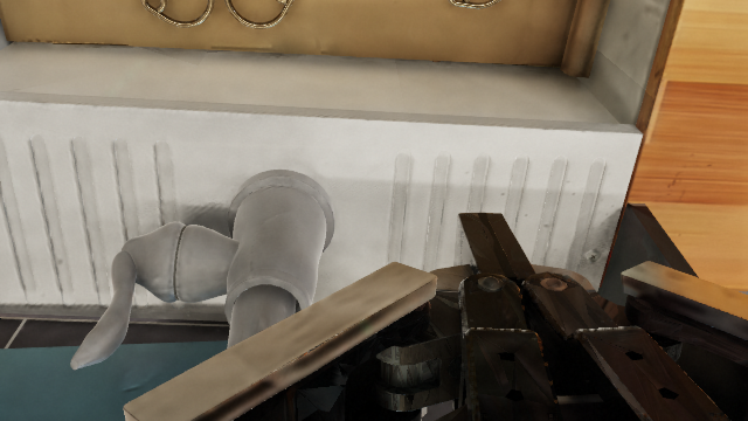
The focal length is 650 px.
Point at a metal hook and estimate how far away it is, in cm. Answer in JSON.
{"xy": [157, 11], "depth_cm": 35.7}
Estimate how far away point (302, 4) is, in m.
0.362
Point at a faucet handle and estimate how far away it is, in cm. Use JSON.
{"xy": [127, 264], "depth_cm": 25.7}
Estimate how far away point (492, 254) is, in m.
0.145
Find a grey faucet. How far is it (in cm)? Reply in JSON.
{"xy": [298, 226], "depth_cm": 27.7}
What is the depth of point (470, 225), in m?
0.160
